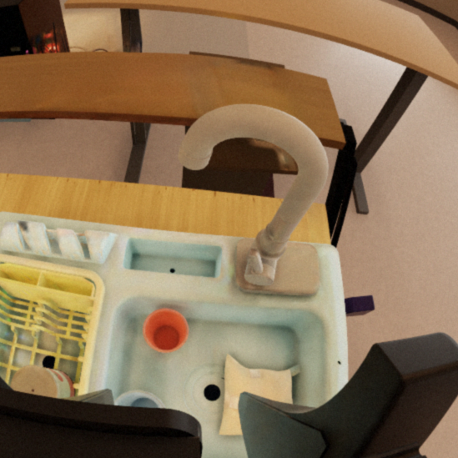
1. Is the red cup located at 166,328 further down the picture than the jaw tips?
No.
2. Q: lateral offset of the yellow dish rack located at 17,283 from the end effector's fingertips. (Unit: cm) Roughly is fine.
I'd say 16 centimetres left.
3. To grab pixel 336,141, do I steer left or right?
Right for pixel 336,141.
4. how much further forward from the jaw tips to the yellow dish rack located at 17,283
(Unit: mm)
Roughly 146 millimetres ahead of the tips.
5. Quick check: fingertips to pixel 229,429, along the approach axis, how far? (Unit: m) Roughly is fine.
I'd say 0.09 metres.
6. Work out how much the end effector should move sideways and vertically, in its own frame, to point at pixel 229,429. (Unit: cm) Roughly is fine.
You'd move 5 centimetres right and 16 centimetres down.
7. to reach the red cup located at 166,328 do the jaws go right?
no
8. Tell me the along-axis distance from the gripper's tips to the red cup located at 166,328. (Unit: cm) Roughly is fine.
Looks like 17 centimetres.
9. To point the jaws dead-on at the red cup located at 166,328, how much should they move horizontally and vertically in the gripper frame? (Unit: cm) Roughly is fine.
It's 2 centimetres left and 9 centimetres down.
